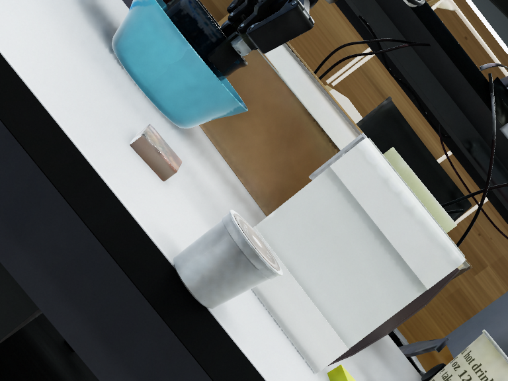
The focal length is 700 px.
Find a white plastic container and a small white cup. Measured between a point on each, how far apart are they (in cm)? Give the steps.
White plastic container: pixel (364, 277), depth ≈ 51.0 cm
Small white cup: pixel (218, 275), depth ≈ 38.3 cm
Gap across the image ≈ 10.2 cm
Depth gap = 51.0 - 38.3 = 12.7 cm
Distance = √(gap across the image² + depth gap²) = √(10.2² + 12.7²) = 16.3 cm
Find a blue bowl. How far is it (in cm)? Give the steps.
Pixel: (145, 32)
Edges: (126, 14), (212, 120)
Size in pixels = √((212 - 126)² + (120 - 14)²) = 136 px
Actual size ≈ 13.8 cm
Depth = focal length · actual size / size in pixels = 700 · 13.8 / 136 = 71.0 cm
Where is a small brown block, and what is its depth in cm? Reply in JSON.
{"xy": [169, 162], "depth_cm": 50.7}
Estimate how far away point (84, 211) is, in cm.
39.7
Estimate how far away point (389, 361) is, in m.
0.95
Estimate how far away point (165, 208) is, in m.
0.47
